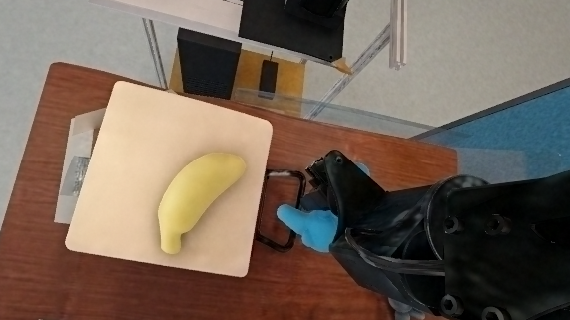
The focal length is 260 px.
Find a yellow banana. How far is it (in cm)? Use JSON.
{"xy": [205, 182], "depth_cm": 20.3}
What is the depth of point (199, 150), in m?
0.23
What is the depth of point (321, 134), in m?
0.38
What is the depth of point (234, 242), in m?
0.23
